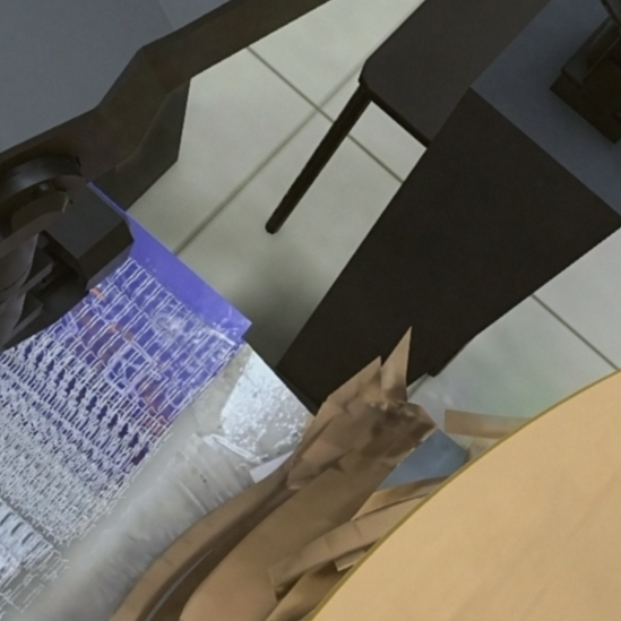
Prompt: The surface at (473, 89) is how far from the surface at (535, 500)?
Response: Around 53.9 centimetres

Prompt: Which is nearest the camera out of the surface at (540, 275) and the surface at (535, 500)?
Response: The surface at (535, 500)

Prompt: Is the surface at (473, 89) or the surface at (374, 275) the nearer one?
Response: The surface at (473, 89)

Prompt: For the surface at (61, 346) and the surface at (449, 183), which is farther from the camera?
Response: The surface at (449, 183)

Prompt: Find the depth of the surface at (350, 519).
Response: Around 56.0 centimetres

